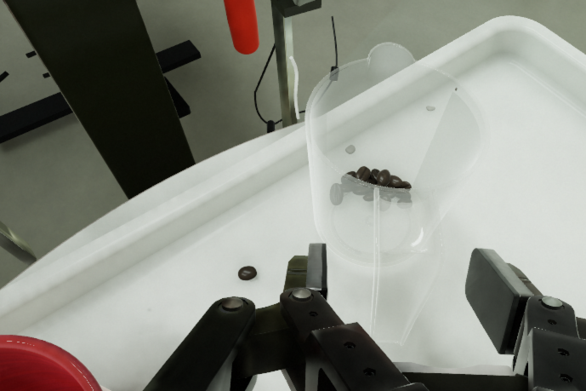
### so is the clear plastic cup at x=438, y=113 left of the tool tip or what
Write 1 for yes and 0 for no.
0

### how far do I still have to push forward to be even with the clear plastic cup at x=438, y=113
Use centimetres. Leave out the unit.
8.0

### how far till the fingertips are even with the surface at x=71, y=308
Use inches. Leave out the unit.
1.9

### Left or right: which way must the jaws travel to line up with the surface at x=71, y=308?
left

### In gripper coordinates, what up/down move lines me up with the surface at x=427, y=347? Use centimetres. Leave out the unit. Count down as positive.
6.8

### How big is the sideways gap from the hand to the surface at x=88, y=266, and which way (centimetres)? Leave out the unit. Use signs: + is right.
-15.0

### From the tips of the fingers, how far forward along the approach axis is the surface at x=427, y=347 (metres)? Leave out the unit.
0.038

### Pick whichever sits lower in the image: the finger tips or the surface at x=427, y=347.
the surface at x=427, y=347

